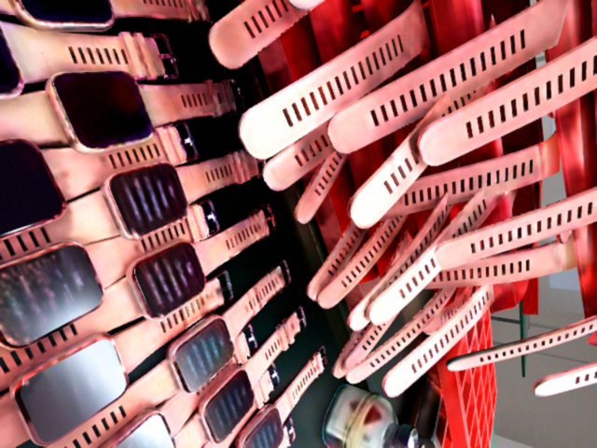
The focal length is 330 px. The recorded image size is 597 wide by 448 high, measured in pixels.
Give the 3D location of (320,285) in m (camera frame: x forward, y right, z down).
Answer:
(0.216, 0.015, 0.041)

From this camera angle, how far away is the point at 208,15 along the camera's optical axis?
0.226 meters

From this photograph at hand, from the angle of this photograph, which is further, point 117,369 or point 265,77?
point 265,77

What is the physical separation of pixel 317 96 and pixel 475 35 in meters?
0.089

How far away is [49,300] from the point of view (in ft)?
0.481

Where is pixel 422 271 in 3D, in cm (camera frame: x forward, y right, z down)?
(16.8, 6.4, 2.4)

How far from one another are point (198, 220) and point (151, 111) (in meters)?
0.072

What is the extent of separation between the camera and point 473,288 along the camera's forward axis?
236 millimetres

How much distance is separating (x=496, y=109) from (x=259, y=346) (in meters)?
0.234

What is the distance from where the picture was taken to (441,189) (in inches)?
6.93

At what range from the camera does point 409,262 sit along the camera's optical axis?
173 millimetres

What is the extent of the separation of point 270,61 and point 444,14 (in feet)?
0.392

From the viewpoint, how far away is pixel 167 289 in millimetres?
192

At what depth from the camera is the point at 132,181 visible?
17.6cm

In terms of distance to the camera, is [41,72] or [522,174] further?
[522,174]

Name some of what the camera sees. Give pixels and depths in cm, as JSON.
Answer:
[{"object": "pink watch", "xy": [215, 410], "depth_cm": 22.1}]

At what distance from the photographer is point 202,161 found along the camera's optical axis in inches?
8.75

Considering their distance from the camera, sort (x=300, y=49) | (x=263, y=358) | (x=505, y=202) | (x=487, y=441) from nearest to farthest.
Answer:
(x=505, y=202) → (x=300, y=49) → (x=263, y=358) → (x=487, y=441)
